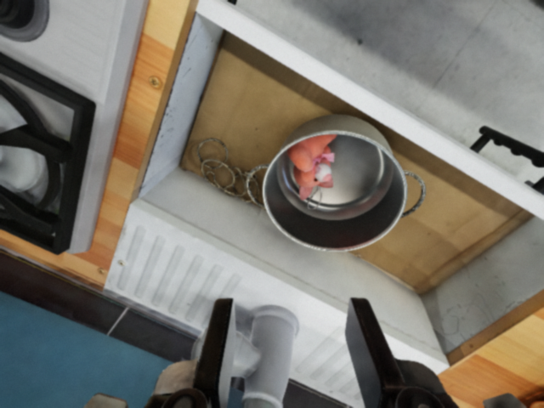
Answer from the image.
Prompt: Please estimate how far the silver metal pot located at (x=380, y=199) lies from the pink doll located at (x=309, y=155). Measure in mm.
Response: 98

Prompt: Please estimate how far the spot at pixel (x=316, y=376) lies from the spot at pixel (x=430, y=41). Measure in mm.
Response: 695

Prompt: Please estimate how far the black bar handle located at (x=501, y=140) lies from the spot at pixel (x=39, y=183). Measure in mm.
Response: 568

Prompt: Please estimate how far the spot at pixel (x=172, y=174) lies from the spot at pixel (x=352, y=221). Measure in mm.
Response: 193

Prompt: Please estimate how far the spot at pixel (x=151, y=13) lies from the spot at pixel (x=359, y=278). Measure in mm.
Response: 299

Prompt: which of the pink doll located at (x=309, y=155) and the silver metal pot located at (x=380, y=199) does the camera see from farther away
Response: silver metal pot

